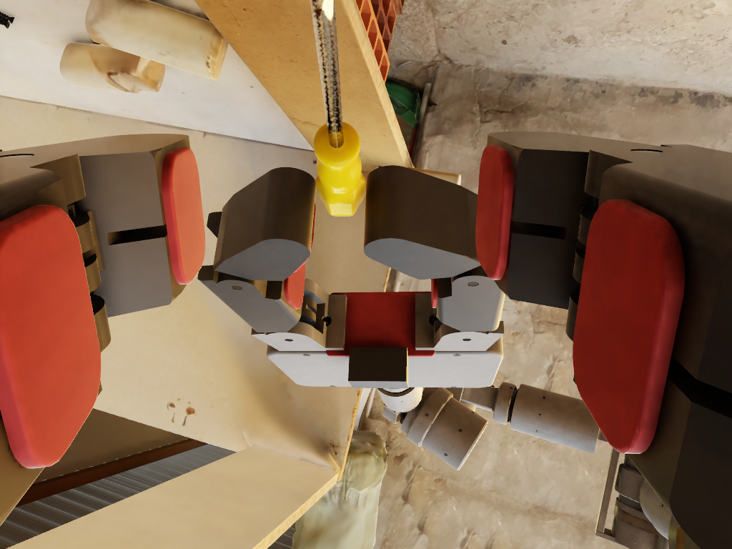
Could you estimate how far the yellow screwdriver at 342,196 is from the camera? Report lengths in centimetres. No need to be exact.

I'd estimate 24 centimetres.

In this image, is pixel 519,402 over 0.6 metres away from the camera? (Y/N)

Y

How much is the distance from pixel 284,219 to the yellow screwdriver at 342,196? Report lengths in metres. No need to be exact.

Straight line: 0.03 metres.

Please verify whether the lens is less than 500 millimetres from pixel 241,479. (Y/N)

N

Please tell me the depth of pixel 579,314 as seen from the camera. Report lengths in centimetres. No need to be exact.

It's 9 centimetres away.

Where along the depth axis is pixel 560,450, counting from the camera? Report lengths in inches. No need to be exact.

Roughly 69 inches.

